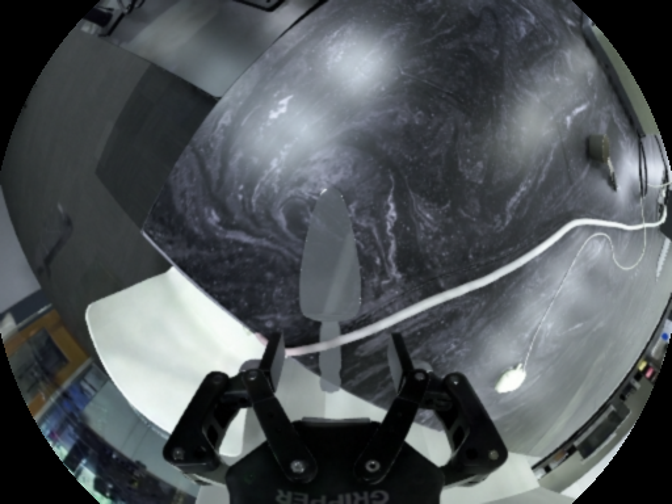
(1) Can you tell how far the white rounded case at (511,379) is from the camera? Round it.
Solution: 25 cm
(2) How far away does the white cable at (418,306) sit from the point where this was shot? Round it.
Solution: 19 cm
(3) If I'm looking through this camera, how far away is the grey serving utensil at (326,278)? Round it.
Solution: 21 cm
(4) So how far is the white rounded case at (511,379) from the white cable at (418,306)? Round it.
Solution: 25 cm
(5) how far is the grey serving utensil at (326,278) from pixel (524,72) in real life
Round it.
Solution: 33 cm
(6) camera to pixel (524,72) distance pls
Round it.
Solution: 15 cm
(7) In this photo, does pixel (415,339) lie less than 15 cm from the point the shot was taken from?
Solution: no
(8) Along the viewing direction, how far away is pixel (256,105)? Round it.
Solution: 17 cm
